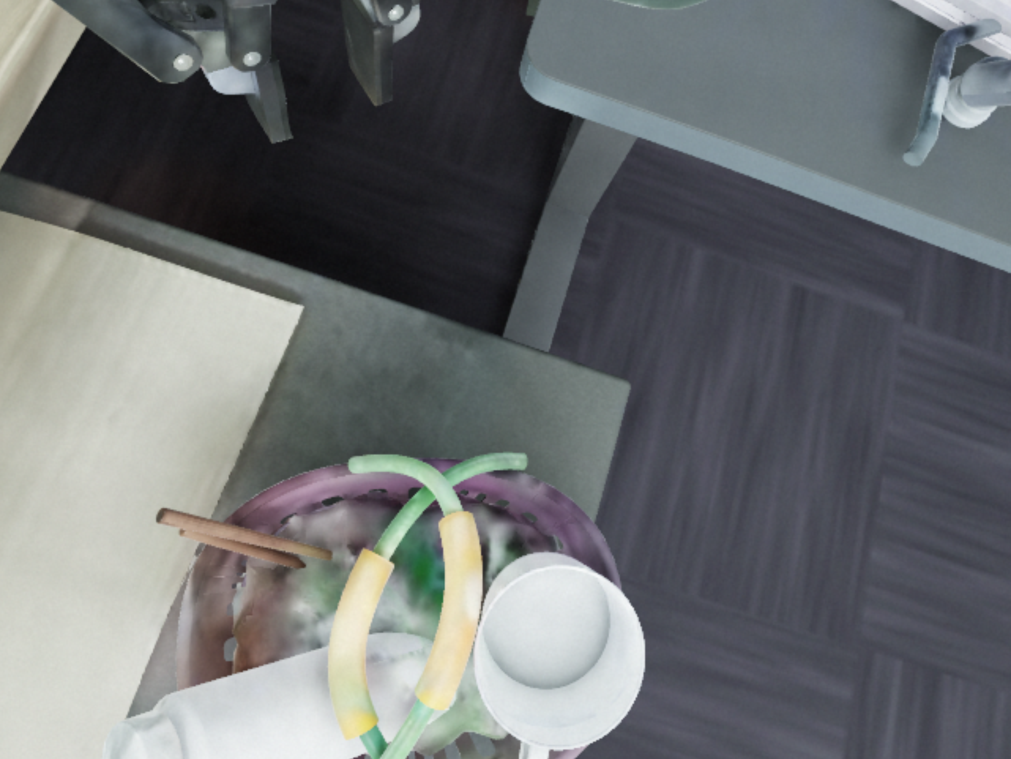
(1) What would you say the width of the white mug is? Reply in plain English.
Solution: It's about 0.072 m across.
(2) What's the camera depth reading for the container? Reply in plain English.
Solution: That's 0.327 m.
